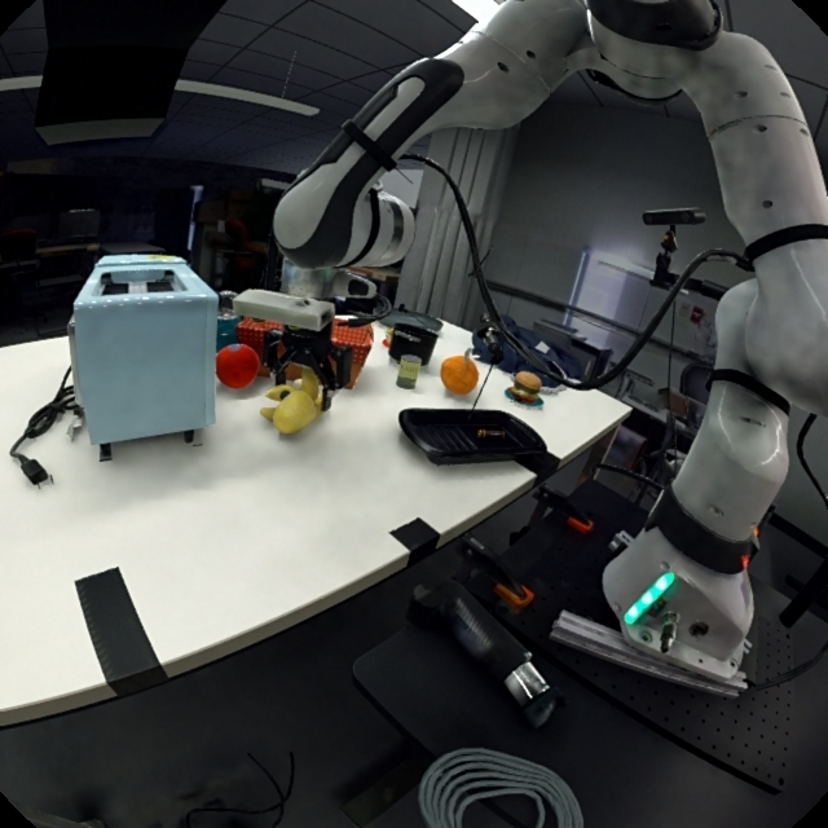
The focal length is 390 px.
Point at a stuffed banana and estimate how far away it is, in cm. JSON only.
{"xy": [303, 397], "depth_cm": 55.1}
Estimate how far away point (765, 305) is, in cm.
20.9
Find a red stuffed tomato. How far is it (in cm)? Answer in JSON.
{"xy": [233, 366], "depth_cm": 60.1}
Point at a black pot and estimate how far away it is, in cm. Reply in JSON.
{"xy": [403, 333], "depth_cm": 86.9}
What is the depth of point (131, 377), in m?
0.37
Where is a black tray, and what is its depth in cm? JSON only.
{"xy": [444, 432], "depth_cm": 65.7}
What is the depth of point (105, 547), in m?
0.28
